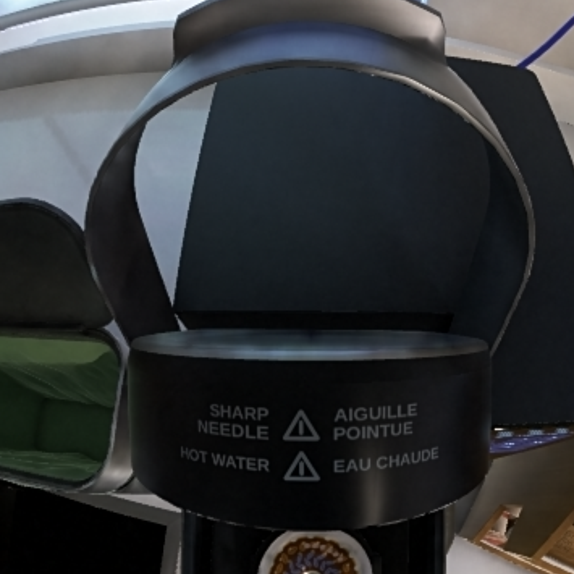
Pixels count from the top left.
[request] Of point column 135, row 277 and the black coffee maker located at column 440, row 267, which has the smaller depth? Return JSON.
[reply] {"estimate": "point column 135, row 277"}
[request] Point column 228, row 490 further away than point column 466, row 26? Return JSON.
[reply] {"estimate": false}
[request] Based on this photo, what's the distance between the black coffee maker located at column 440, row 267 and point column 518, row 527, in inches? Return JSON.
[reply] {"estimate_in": 9.9}
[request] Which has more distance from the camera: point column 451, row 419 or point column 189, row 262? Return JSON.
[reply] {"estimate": "point column 189, row 262"}
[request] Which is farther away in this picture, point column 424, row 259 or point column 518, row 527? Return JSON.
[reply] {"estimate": "point column 518, row 527"}
